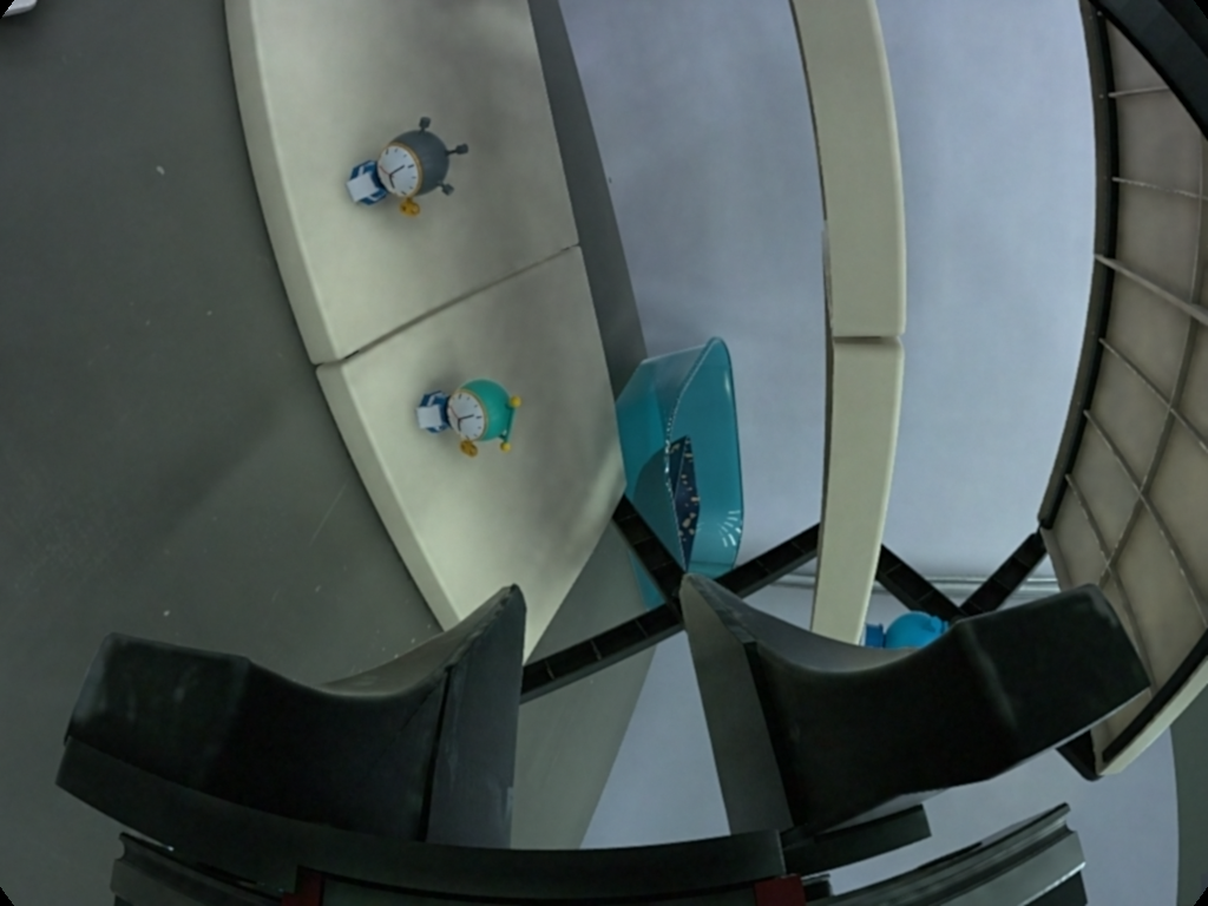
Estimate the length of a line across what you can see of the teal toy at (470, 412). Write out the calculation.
Physical size ≈ 2.9 cm
Edges: (458, 435), (489, 379)
Size in the image = √((489 - 458)² + (435 - 379)²) = 64 px
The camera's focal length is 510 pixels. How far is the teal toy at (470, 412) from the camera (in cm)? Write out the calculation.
Depth = focal length · physical size / size in the image = 510 · 2.9 / 64 = 23.1 cm
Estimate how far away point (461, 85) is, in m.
0.24
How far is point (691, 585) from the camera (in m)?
0.13
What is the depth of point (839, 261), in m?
0.10
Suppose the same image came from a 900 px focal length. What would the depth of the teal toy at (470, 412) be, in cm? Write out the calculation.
Depth = focal length · physical size / size in the image = 900 · 2.9 / 64 = 40.8 cm
